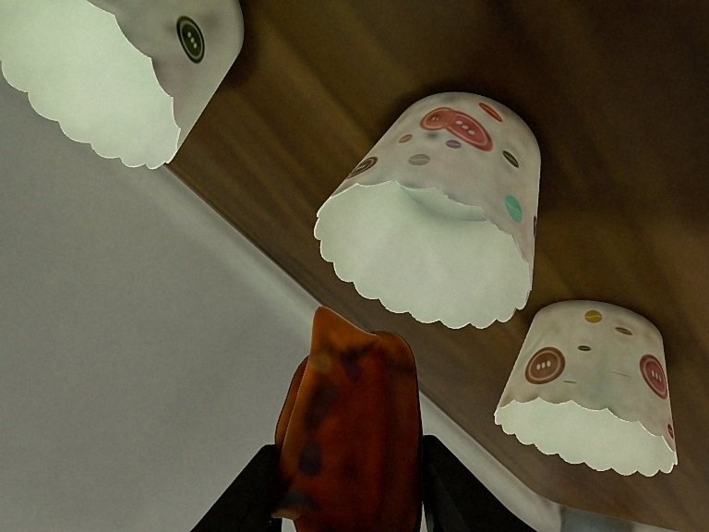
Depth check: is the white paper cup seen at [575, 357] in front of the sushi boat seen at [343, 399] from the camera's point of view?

No.

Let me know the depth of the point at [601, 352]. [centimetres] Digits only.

16.7

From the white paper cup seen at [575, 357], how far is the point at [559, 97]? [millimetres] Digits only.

91

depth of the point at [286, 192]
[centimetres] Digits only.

20.6

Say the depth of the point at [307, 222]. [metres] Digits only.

0.217

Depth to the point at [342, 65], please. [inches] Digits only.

5.6

